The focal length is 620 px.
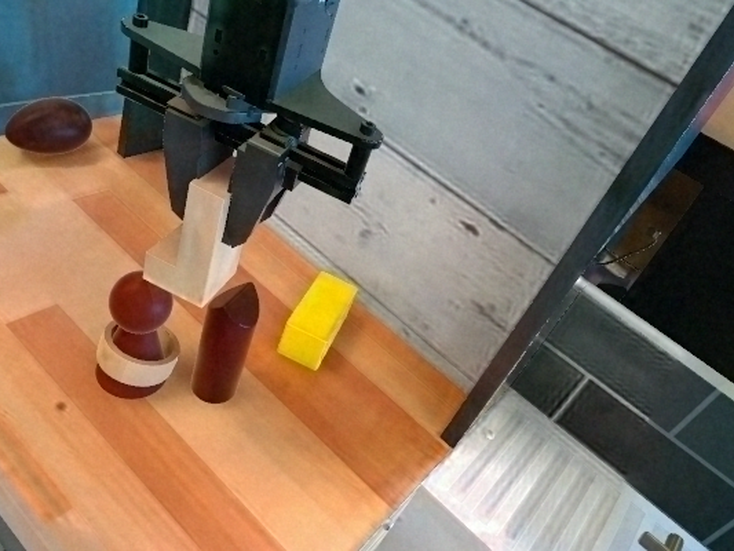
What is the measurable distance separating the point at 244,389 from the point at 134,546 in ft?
0.349

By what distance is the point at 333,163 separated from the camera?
22.6 centimetres

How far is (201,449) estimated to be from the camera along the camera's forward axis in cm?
32.8

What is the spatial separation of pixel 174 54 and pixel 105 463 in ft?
0.667

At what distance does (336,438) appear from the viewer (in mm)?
361

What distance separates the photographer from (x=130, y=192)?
1.526 ft

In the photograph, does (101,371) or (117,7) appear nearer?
(101,371)

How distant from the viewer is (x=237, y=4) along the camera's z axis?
0.193 meters

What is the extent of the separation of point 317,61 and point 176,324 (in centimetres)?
21.3

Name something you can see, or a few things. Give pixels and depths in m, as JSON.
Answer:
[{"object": "light tan ring", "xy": [148, 376], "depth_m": 0.327}, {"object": "dark brown egg", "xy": [26, 126], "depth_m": 0.435}, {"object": "yellow block", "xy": [313, 343], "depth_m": 0.379}]

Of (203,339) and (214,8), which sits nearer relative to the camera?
(214,8)

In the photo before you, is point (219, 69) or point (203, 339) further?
point (203, 339)

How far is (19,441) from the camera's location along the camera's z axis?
0.301m

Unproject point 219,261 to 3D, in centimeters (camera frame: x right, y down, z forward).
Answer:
(-6.1, -0.6, 25.4)

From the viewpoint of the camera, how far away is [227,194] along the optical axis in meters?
0.230

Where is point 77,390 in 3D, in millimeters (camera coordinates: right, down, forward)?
(-155, 61, 331)

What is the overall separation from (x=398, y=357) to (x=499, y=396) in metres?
0.075

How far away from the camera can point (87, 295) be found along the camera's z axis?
0.380 metres
